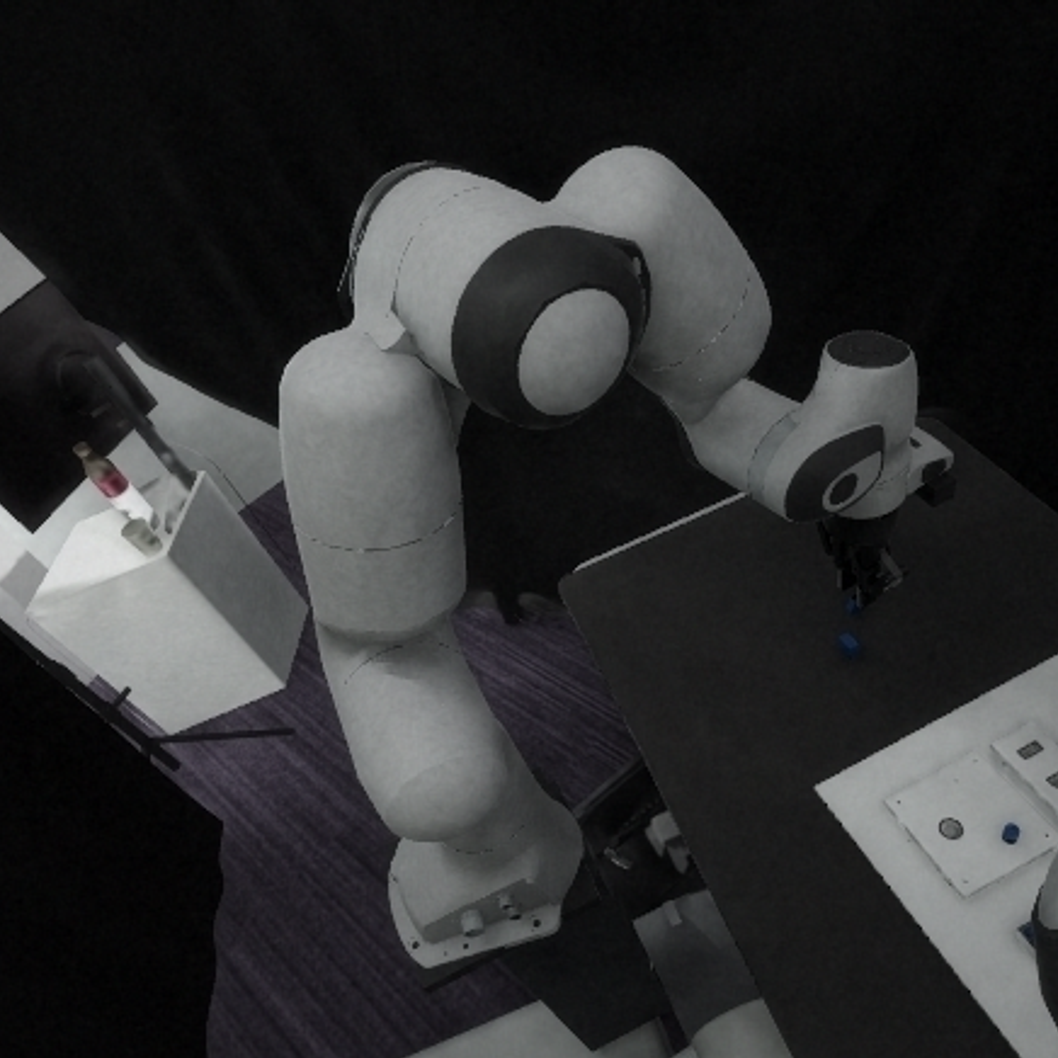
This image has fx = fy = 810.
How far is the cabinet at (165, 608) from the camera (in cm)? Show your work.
Physical span ≈ 60.7 cm
Endpoints: (94, 515), (240, 705)
Apparent span = sqrt((240 - 94)^2 + (705 - 515)^2) = 240 px
Depth = focal length * physical span / apparent span = 810 * 60.7 / 240 = 204.9 cm
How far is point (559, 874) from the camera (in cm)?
83.2
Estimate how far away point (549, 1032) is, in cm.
126.2
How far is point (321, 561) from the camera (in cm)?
50.2
